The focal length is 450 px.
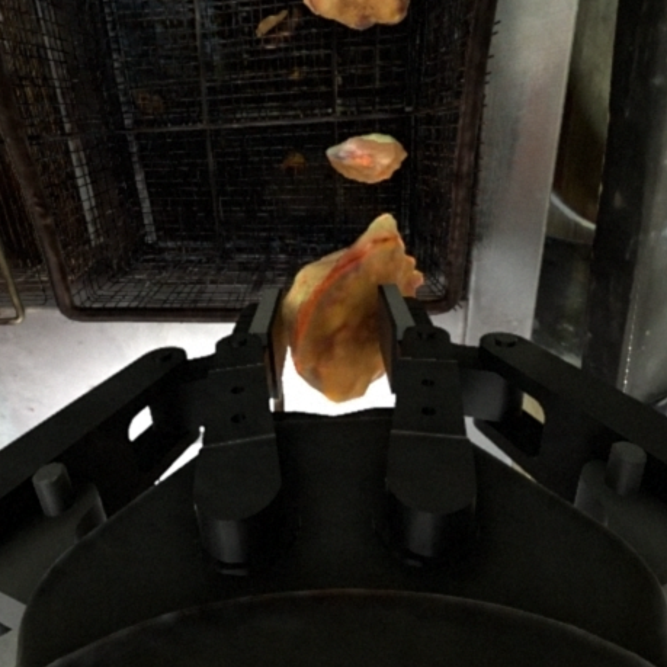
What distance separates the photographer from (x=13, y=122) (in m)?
0.225

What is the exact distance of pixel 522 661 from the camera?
1.13 inches

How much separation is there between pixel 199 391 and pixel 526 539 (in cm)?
7.8

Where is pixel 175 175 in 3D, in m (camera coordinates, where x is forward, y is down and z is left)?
(0.361, -0.134, 0.133)

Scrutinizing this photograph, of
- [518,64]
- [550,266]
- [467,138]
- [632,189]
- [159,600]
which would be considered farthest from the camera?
[550,266]

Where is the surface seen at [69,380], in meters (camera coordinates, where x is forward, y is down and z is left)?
(0.407, 0.040, 0.240)

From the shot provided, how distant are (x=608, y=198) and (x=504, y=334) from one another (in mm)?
333

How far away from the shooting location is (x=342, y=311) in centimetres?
14.2

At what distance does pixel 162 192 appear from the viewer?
0.368 meters

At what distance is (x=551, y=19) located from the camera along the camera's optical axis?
0.273m

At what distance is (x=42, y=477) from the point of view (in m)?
0.077

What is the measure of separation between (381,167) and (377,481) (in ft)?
0.949

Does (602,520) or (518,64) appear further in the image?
(518,64)

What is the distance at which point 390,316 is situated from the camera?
130 mm

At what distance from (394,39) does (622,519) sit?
34.8 centimetres

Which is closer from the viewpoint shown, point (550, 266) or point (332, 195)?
point (332, 195)

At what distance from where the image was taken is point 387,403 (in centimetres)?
41.8
